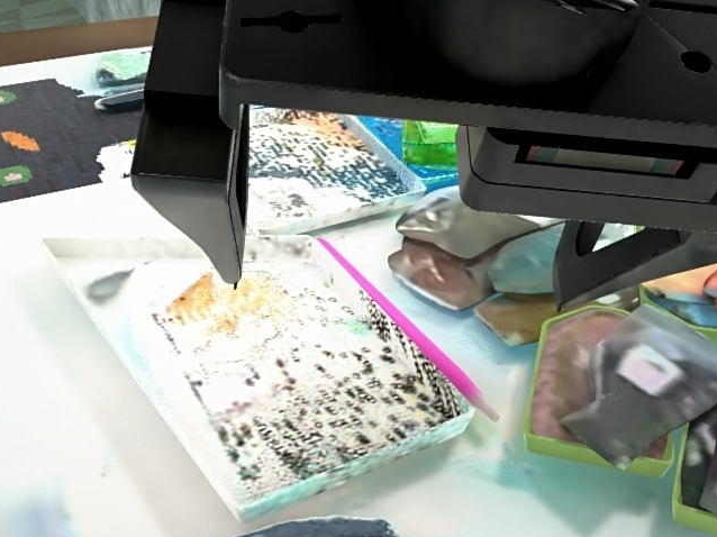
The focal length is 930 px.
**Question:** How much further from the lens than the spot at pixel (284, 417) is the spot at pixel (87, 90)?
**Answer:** 23.7 cm

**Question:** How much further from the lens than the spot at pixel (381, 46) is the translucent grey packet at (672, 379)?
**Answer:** 12.9 cm

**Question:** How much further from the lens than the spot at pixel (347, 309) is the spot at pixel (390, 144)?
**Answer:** 12.4 cm

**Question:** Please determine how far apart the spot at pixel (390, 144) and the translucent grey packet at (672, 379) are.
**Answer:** 21.5 cm

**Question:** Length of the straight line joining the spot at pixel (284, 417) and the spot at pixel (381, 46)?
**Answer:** 15.6 cm

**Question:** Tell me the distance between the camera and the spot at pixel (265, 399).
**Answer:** 30.2 cm

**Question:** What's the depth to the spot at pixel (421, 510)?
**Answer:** 26.7 cm

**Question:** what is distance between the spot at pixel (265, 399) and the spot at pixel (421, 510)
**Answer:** 6.5 cm

